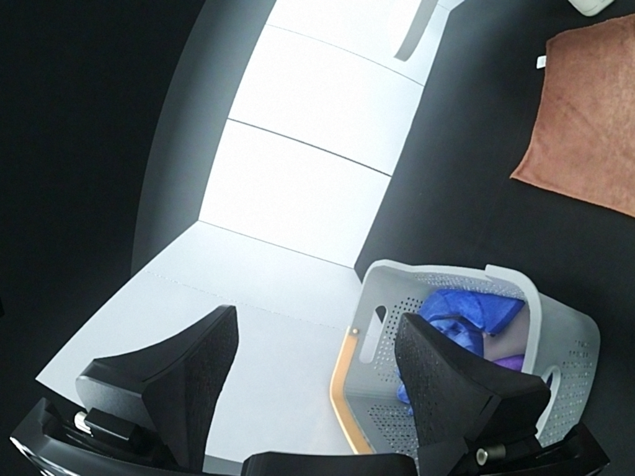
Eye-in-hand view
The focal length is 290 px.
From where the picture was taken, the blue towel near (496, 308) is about 0.348 metres away.
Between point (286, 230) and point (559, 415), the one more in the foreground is point (559, 415).
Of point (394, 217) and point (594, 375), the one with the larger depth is point (394, 217).
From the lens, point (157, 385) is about 0.052 metres away.
